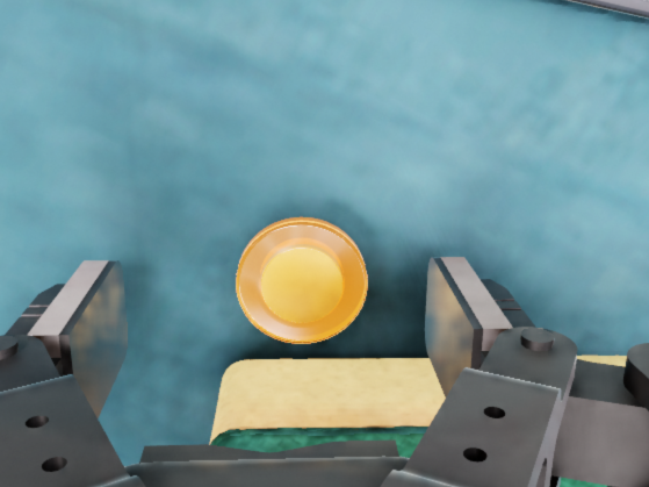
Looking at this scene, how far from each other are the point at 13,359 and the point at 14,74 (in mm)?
69

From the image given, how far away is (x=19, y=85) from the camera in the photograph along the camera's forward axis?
5.90 inches

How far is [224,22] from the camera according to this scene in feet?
0.48

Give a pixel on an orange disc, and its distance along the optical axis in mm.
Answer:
(300,266), 159 mm

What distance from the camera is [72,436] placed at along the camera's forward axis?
0.08 m

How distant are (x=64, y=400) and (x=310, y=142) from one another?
8.5 centimetres

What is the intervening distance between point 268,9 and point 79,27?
0.126 ft

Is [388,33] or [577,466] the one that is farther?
[388,33]

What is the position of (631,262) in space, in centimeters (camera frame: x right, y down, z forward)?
(7.1, 0.4, 16.9)

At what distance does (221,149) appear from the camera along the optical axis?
15.6cm

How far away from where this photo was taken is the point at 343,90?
153 millimetres

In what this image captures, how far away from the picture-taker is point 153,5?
0.15 m

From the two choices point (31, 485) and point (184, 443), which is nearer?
point (31, 485)

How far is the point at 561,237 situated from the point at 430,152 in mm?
37

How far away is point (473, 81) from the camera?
15.4cm

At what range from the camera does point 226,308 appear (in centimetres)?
16.9

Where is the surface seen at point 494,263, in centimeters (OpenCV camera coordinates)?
(3.9, 0.5, 16.8)

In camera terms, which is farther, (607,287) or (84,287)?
(607,287)
